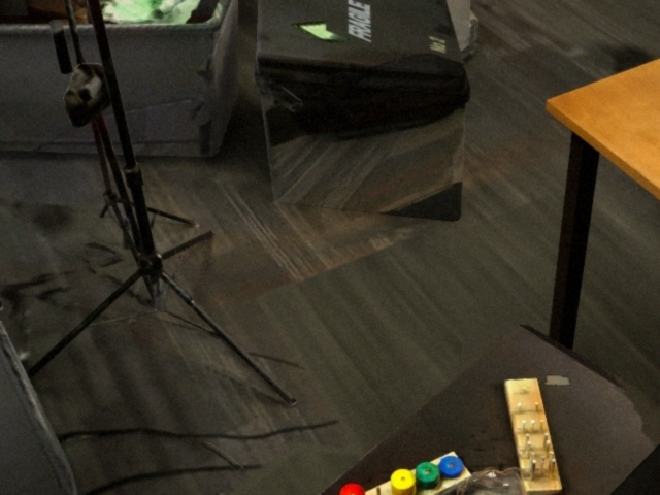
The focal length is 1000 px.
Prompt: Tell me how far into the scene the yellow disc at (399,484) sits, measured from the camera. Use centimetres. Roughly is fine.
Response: The yellow disc at (399,484) has a depth from the camera of 146 centimetres.

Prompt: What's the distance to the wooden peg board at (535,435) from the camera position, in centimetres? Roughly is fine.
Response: The wooden peg board at (535,435) appears at a camera distance of 154 centimetres.

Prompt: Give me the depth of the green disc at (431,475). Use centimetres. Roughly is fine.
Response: Along the camera's viewing axis, the green disc at (431,475) is 148 centimetres out.

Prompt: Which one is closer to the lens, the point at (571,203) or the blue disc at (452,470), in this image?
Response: Of the point at (571,203) and the blue disc at (452,470), the one in front from the camera's view is the blue disc at (452,470).

